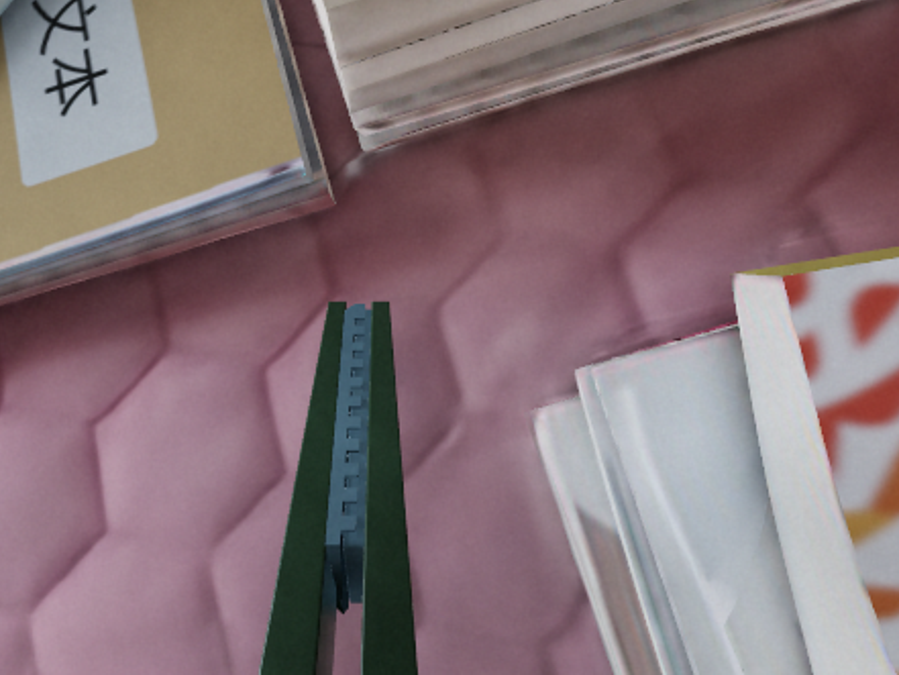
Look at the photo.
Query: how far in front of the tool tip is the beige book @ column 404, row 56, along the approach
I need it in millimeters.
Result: 80 millimeters
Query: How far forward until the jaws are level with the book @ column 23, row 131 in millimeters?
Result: 107 millimeters
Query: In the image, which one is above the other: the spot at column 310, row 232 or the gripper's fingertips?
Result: the spot at column 310, row 232
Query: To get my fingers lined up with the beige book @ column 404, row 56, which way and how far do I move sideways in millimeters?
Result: 11 millimeters right
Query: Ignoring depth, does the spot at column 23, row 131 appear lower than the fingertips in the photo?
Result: no
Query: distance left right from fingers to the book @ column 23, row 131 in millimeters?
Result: 127 millimeters left
